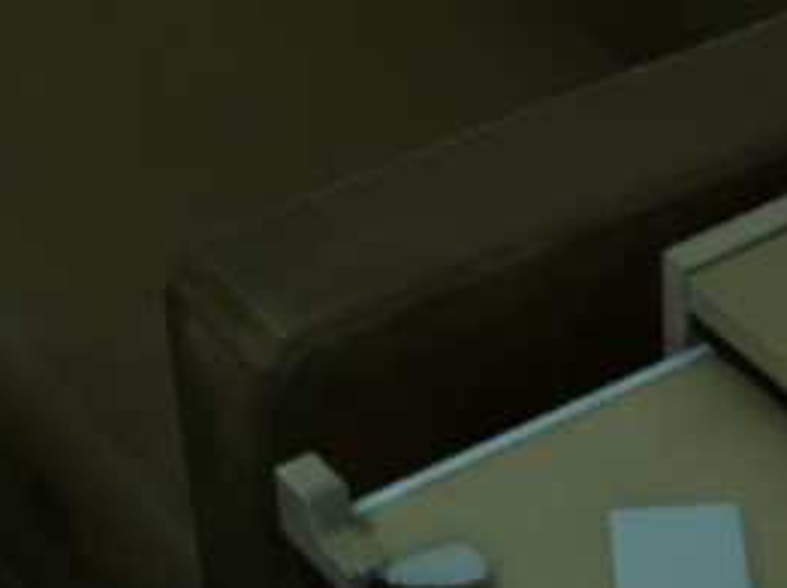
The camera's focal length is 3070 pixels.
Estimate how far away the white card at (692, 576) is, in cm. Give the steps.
Actual size ≈ 5.4 cm
Edge pixels: (615, 584), (747, 572)
Size in the image = √((747 - 615)² + (584 - 572)²) = 133 px
Depth = focal length · actual size / size in the image = 3070 · 5.4 / 133 = 124.6 cm
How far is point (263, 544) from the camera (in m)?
1.450
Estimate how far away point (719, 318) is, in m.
1.334
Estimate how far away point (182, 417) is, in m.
1.479
